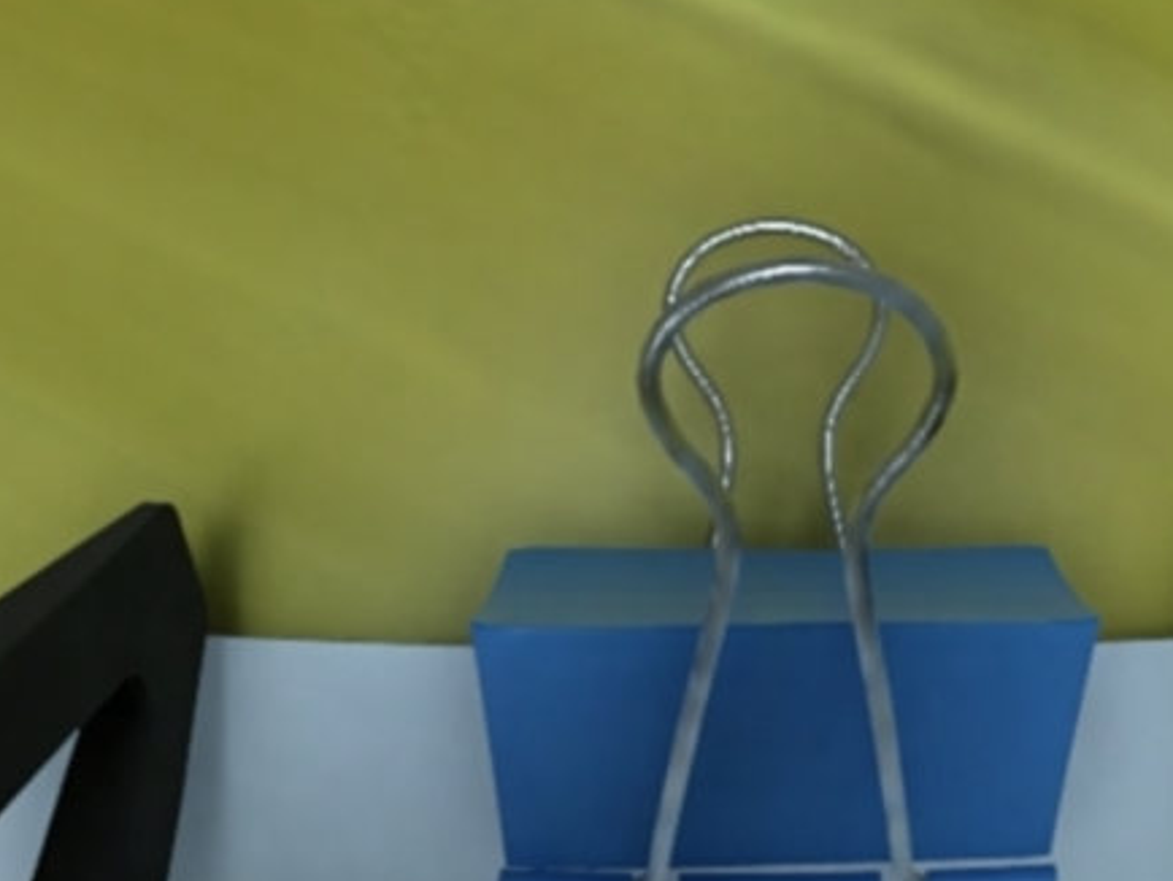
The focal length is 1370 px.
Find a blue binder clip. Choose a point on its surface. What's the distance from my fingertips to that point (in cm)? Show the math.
Where the fingertips would meet: pixel (710, 568), depth ≈ 11.3 cm
Blue binder clip: pixel (971, 679), depth ≈ 10.6 cm
Ahead = object depth - fingertip depth = 10.6 - 11.3 = -0.7 cm
Right of the fingertips ≈ 2.1 cm
Down from the fingertips ≈ 0.8 cm
Straight-line distance = √(ahead² + right² + down²) = √((-0.7)² + 2.1² + 0.8²) = 2.4 cm
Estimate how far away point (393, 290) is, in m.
0.13
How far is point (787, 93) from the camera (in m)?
0.13
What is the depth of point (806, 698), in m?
0.11
